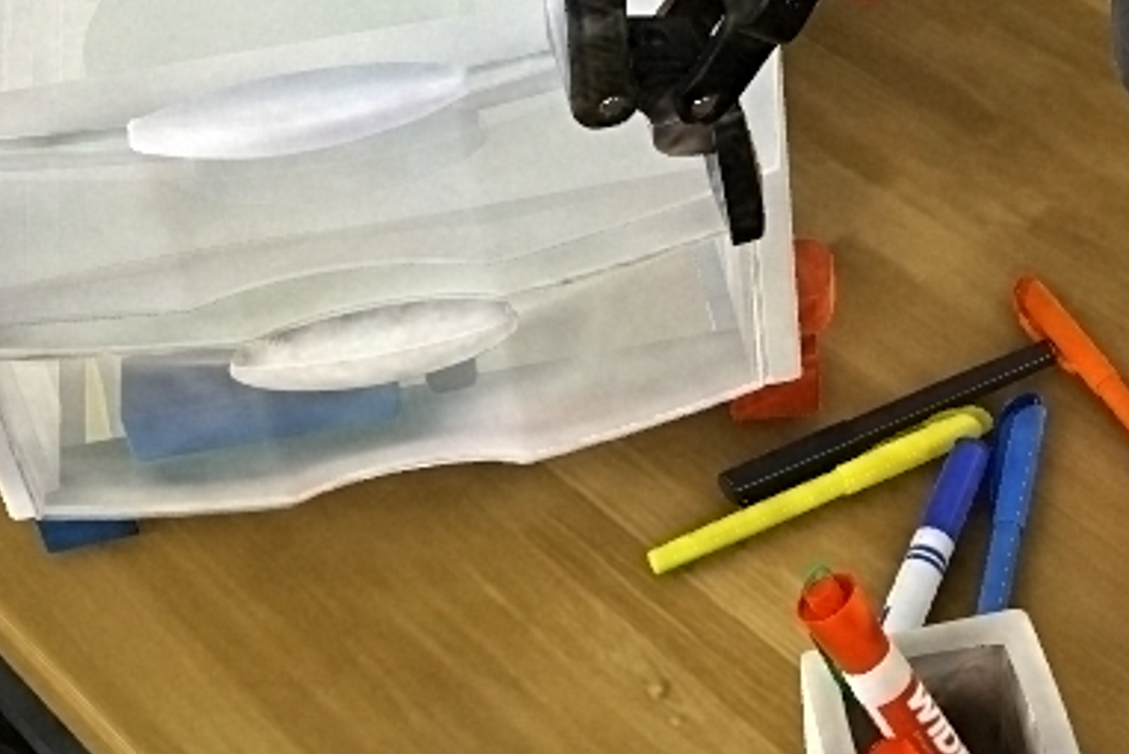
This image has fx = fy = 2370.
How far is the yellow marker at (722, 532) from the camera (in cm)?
84.2
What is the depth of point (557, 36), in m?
0.462
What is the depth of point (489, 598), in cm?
82.1
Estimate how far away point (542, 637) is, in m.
0.807
